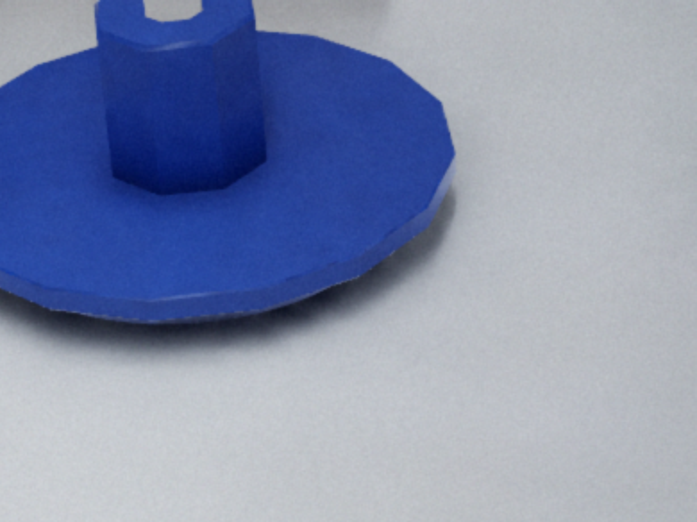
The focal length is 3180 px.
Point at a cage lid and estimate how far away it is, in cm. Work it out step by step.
Location: (260, 202)
Endpoints: (192, 17), (192, 323)
Apparent size = 323 − 17 = 306 px
Actual size ≈ 4.1 cm
Distance = focal length × actual size ÷ apparent size = 3180 × 4.1 ÷ 306 = 42.6 cm
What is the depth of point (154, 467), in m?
0.390
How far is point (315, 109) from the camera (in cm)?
44.0
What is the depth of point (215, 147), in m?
0.421
